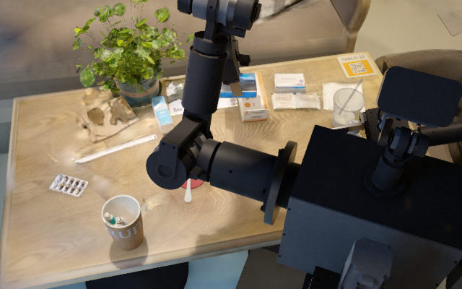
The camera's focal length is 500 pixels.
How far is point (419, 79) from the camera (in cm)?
71.6
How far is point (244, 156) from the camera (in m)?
0.942
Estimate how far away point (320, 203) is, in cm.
82.4
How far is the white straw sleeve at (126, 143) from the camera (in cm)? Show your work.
Physical size ≈ 24.0 cm
Endpoints: (75, 161), (156, 134)
Apparent size = sqrt((156 - 75)^2 + (161 - 134)^2) = 85 px
Distance = focal length * physical size / apparent size = 500 * 24.0 / 85 = 141.2 cm
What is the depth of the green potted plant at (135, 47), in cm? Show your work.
Physical size ≈ 22.7 cm
Endpoints: (118, 93), (146, 18)
Apparent size = sqrt((146 - 118)^2 + (93 - 18)^2) = 80 px
Distance = focal length * physical size / apparent size = 500 * 22.7 / 80 = 141.9 cm
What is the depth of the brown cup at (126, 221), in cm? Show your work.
Physical size ≈ 8.4 cm
Endpoints: (108, 230), (141, 214)
Apparent size = sqrt((141 - 108)^2 + (230 - 214)^2) = 37 px
Distance = focal length * physical size / apparent size = 500 * 8.4 / 37 = 113.5 cm
